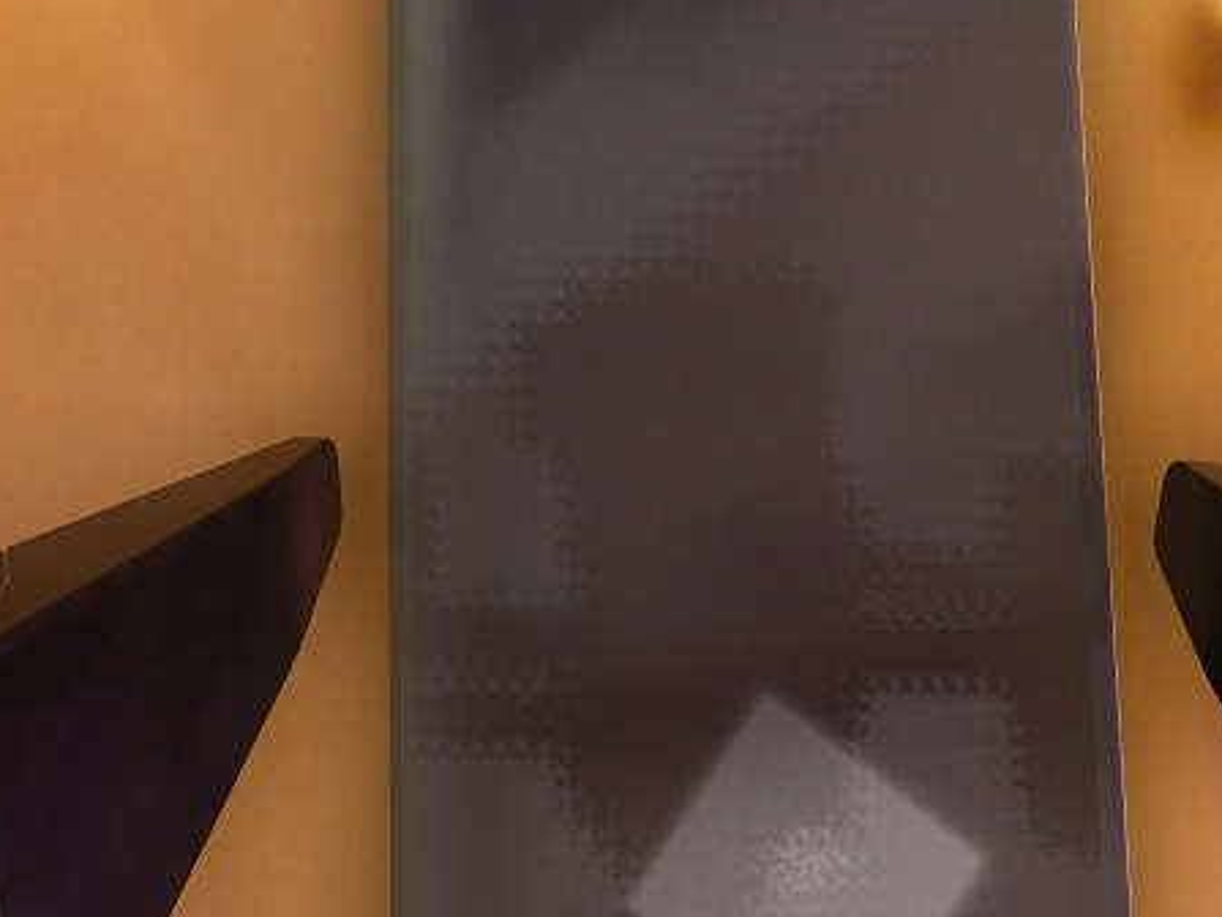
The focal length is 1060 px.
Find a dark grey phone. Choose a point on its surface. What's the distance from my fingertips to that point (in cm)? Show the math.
Where the fingertips would meet: pixel (746, 499), depth ~ 11.0 cm
Dark grey phone: pixel (606, 730), depth ~ 10.8 cm
Ahead = object depth - fingertip depth = 10.8 - 11.0 = -0.2 cm
Right of the fingertips ~ -1.4 cm
Down from the fingertips ~ 2.3 cm
Straight-line distance = sqrt(ahead**2 + right**2 + down**2) = sqrt((-0.2)**2 + (-1.4)**2 + 2.3**2) = 2.7 cm
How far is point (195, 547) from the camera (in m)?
0.081
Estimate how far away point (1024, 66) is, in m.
0.113
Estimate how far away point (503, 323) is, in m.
0.111
